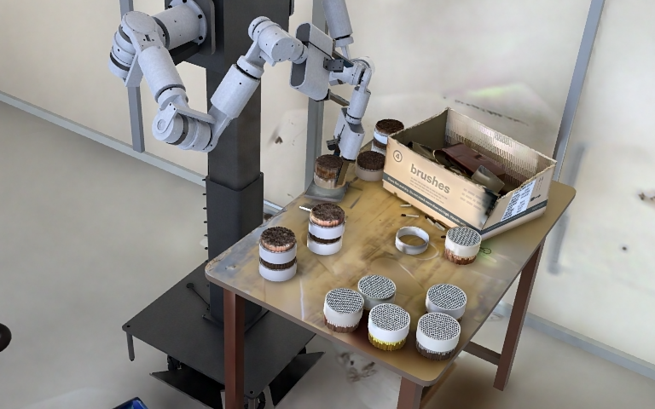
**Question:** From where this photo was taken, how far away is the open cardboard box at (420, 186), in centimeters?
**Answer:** About 230 centimetres

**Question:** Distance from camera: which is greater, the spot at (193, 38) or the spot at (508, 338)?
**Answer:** The spot at (508, 338)

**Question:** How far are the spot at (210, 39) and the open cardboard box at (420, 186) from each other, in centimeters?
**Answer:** About 74 centimetres

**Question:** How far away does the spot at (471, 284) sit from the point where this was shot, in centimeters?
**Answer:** About 207 centimetres

